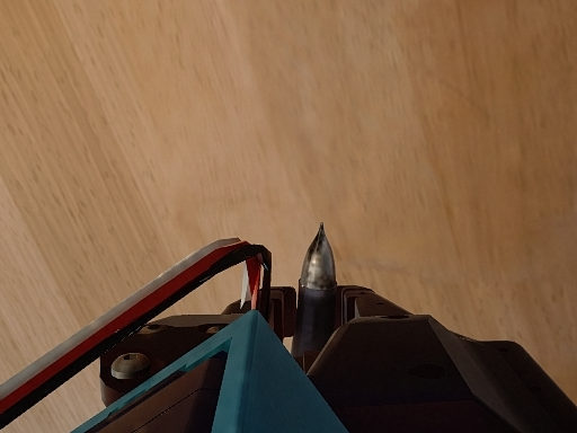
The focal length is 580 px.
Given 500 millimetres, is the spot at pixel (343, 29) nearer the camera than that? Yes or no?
Yes
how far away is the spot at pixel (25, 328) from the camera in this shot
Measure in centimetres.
Roughly 31.0 centimetres from the viewpoint.
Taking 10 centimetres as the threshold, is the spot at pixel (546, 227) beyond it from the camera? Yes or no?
Yes
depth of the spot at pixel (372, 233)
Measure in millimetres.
Roughly 244 millimetres from the viewpoint.
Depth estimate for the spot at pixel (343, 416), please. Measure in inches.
It's about 2.5 inches away.
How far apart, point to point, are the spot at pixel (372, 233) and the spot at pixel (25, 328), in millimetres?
I'd say 194 millimetres.
